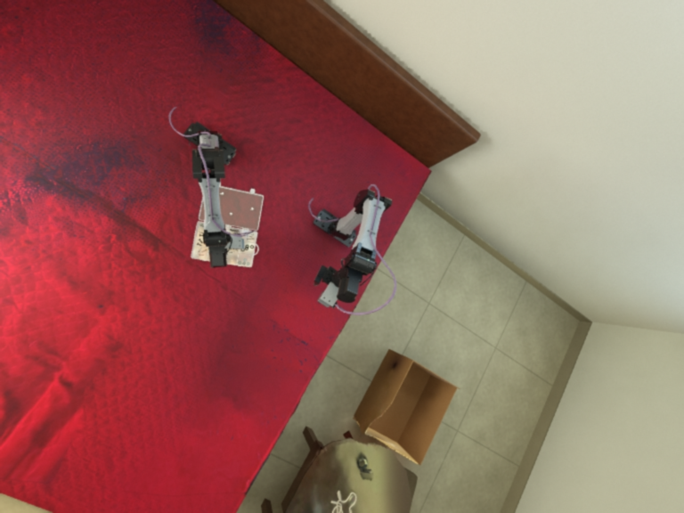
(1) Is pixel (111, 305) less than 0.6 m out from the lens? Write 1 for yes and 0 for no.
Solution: 0
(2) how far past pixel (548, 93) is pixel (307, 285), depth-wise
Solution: 0.4 m
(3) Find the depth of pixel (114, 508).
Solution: 1.3 m
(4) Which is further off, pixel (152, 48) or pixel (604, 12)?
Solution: pixel (152, 48)
